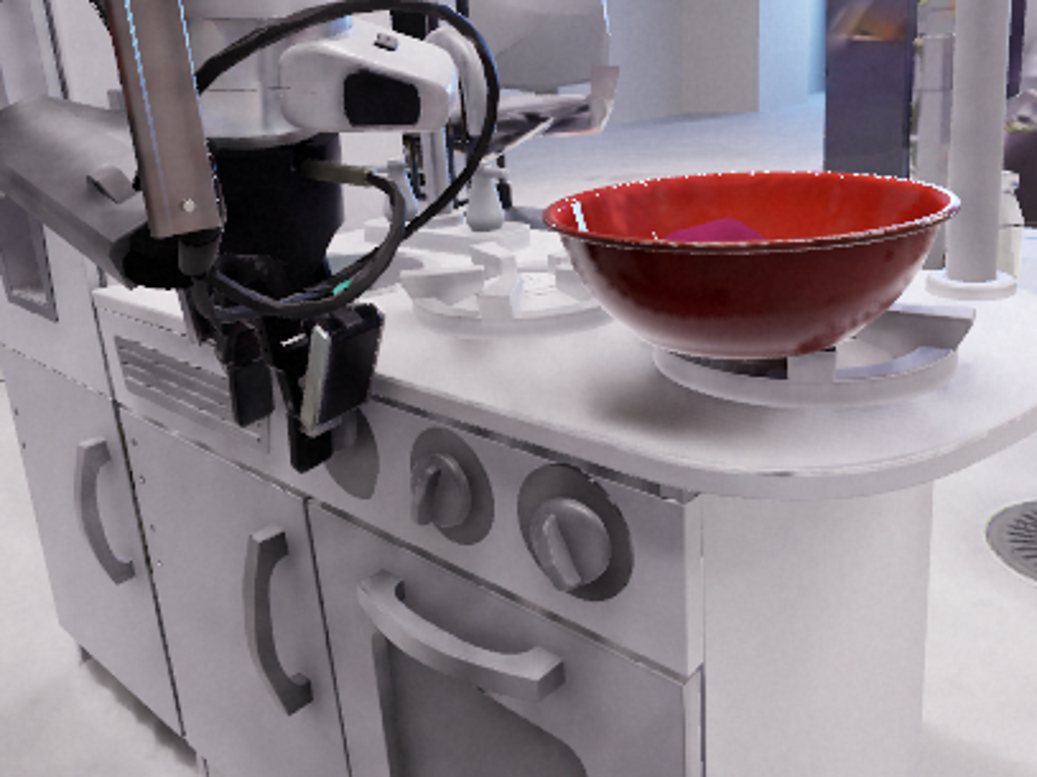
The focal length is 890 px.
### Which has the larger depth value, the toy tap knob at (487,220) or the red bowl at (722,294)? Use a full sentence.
For the toy tap knob at (487,220) versus the red bowl at (722,294), the deeper object is the toy tap knob.

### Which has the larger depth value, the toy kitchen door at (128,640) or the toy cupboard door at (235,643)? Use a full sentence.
For the toy kitchen door at (128,640) versus the toy cupboard door at (235,643), the deeper object is the toy kitchen door.

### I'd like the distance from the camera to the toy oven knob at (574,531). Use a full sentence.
Measured from the camera, the toy oven knob at (574,531) is 13.9in away.

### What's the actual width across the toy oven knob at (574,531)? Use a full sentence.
Width-wise, the toy oven knob at (574,531) comes in at 1.2in.

